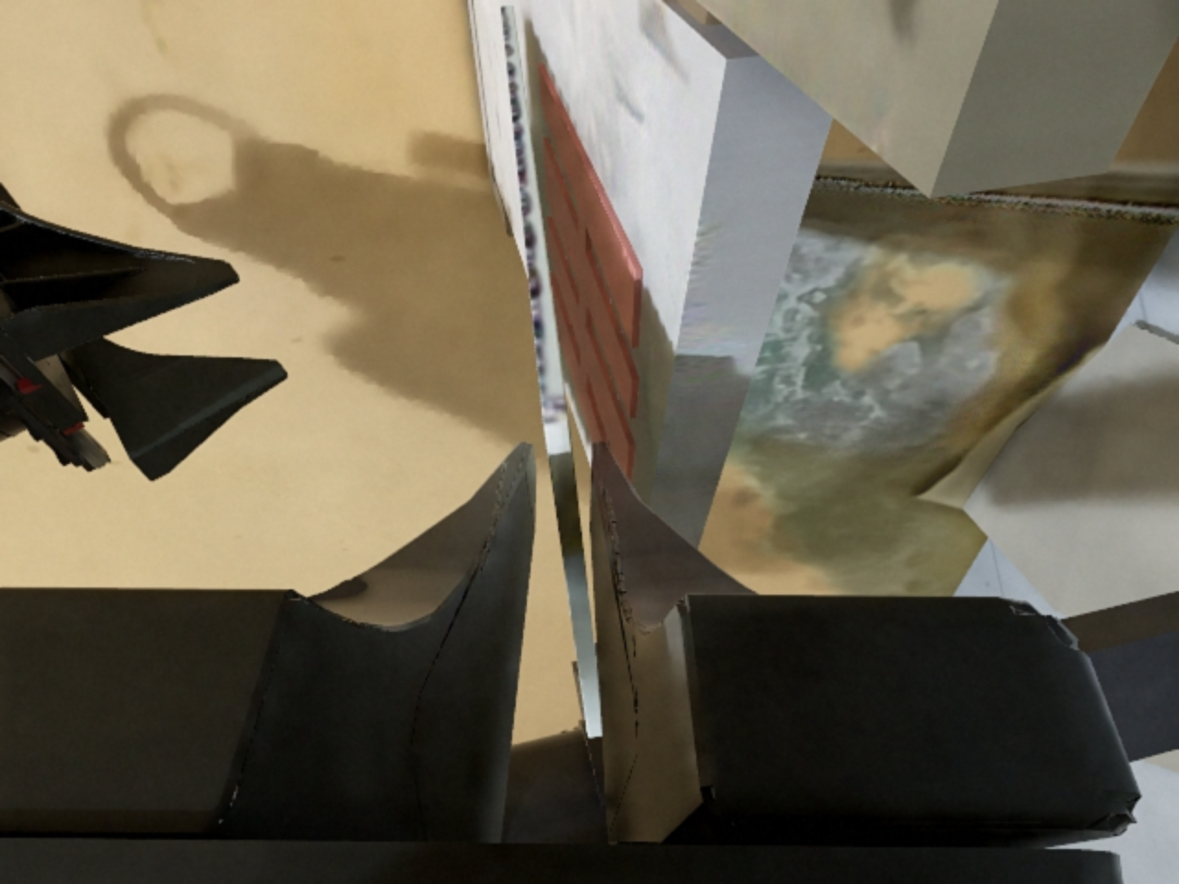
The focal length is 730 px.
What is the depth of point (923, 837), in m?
0.035
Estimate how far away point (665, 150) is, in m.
0.129
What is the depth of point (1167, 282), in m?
0.714
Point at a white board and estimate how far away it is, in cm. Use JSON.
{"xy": [548, 326], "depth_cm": 14.1}
